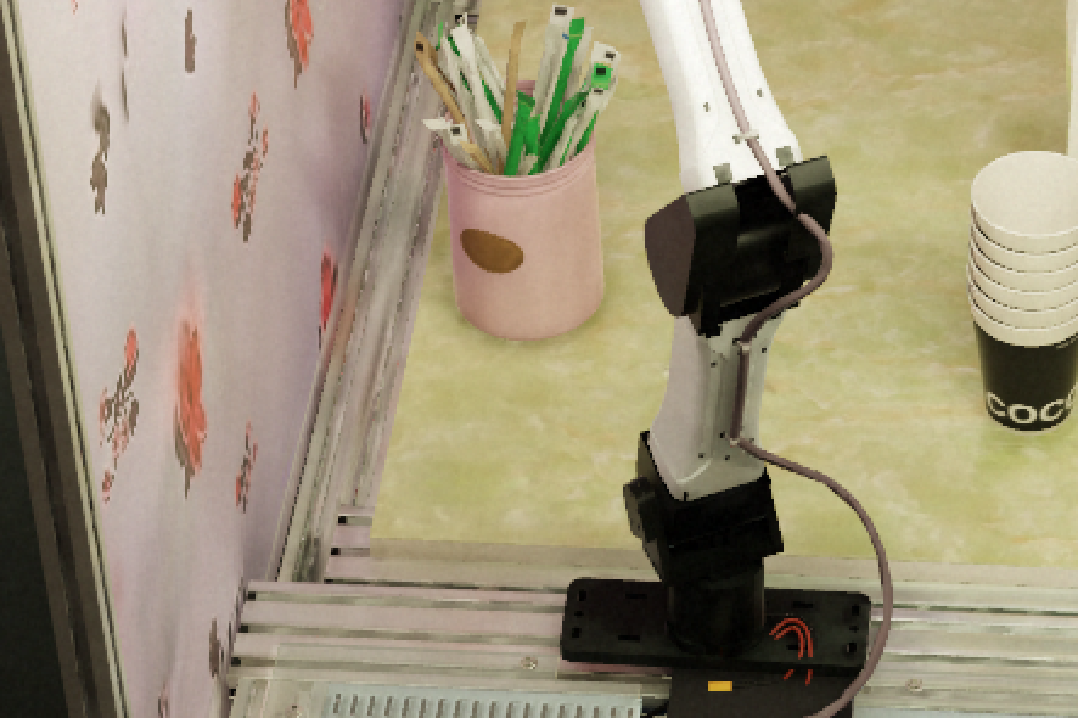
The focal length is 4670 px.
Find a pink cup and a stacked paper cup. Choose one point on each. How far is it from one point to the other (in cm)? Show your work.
Pink cup: pixel (534, 232), depth: about 322.5 cm
Stacked paper cup: pixel (1040, 191), depth: about 316.1 cm
Offset in the image plane: about 34.9 cm
Depth offset = 322.5 - 316.1 = 6.4 cm
Distance = sqrt(offset in the image plane^2 + depth offset^2) = sqrt(34.9^2 + 6.4^2) = 35.5 cm
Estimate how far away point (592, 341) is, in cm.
329.1
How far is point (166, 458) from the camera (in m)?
2.873
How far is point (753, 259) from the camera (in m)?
2.758
